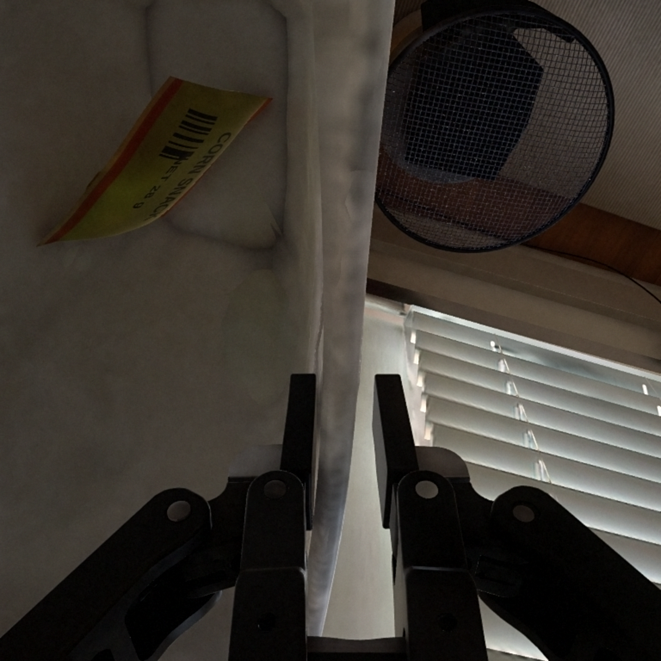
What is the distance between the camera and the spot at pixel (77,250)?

34.0 centimetres

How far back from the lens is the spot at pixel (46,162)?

30.2 centimetres

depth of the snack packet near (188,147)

30.7 centimetres

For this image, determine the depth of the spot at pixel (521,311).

102.2 centimetres

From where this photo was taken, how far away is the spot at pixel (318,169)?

28.9 centimetres

